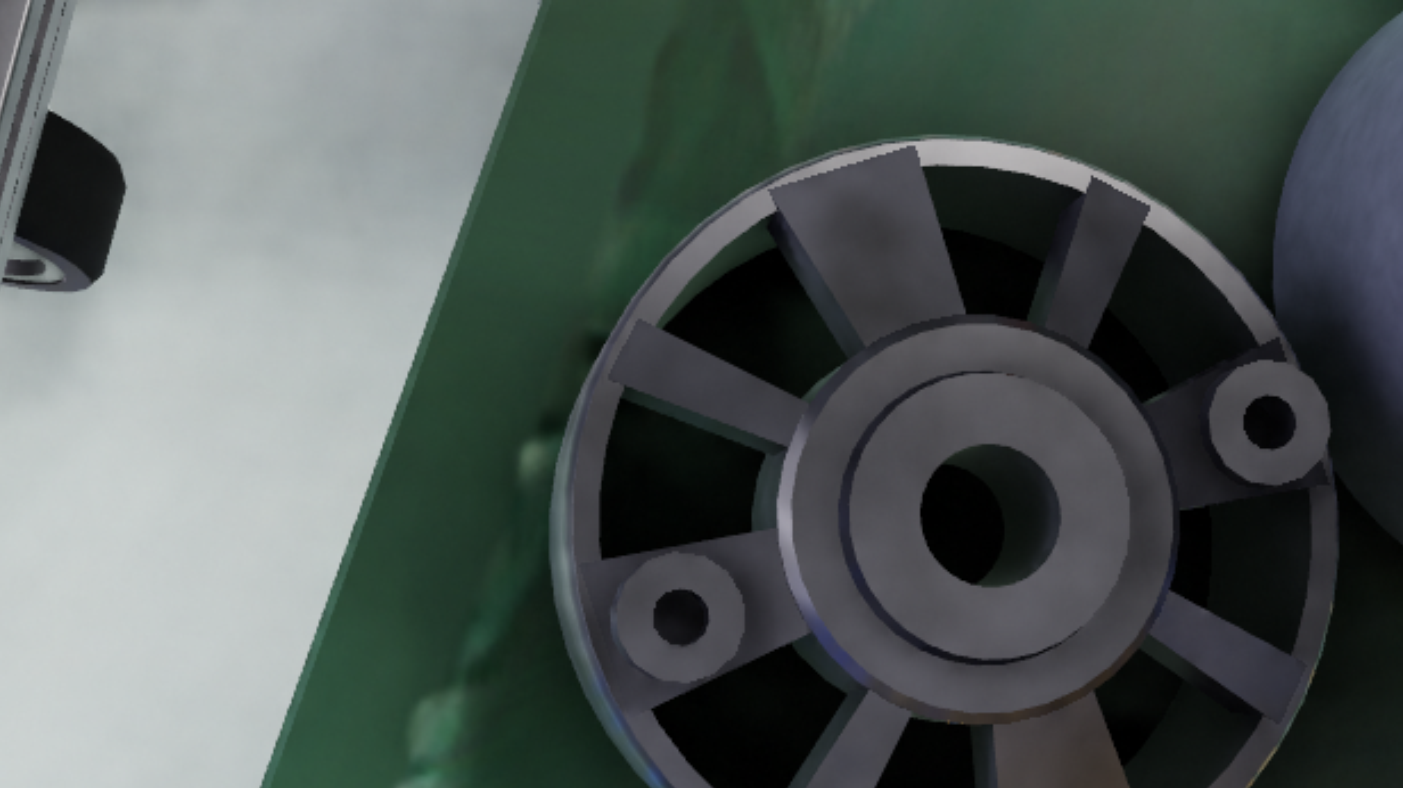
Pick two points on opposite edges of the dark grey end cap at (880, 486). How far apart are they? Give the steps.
Real span ≈ 7.3 cm
Opposite edges: (615, 327), (1287, 730)
Apparent span = √((1287 − 615)² + (730 − 327)²) = 784 px
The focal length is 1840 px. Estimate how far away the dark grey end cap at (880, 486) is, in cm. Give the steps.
Distance = focal length × real span ÷ apparent span = 1840 × 7.3 ÷ 784 = 17.1 cm
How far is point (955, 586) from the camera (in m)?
0.162
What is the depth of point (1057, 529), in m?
0.164
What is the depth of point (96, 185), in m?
0.652
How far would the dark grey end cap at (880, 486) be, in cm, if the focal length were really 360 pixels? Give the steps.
Distance = focal length × real span ÷ apparent span = 360 × 7.3 ÷ 784 = 3.4 cm
